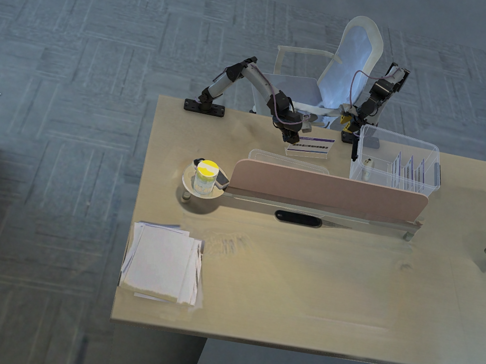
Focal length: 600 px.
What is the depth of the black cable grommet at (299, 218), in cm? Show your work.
True size ≈ 33.3 cm
Opposite edges: (274, 214), (346, 228)
Size in pixels = √((346 - 274)² + (228 - 214)²) = 73 px
Depth = focal length · true size / size in pixels = 600 · 33.3 / 73 = 273.7 cm
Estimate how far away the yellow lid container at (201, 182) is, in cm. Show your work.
True size ≈ 7.8 cm
Opposite edges: (194, 181), (213, 186)
Size in pixels = √((213 - 194)² + (186 - 181)²) = 20 px
Depth = focal length · true size / size in pixels = 600 · 7.8 / 20 = 234.0 cm
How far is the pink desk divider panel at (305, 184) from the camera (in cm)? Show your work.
True size ≈ 82.0 cm
Opposite edges: (233, 171), (424, 208)
Size in pixels = √((424 - 233)² + (208 - 171)²) = 195 px
Depth = focal length · true size / size in pixels = 600 · 82.0 / 195 = 252.3 cm
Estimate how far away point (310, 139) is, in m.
2.723
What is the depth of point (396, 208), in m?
2.550
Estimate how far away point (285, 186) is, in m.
2.486
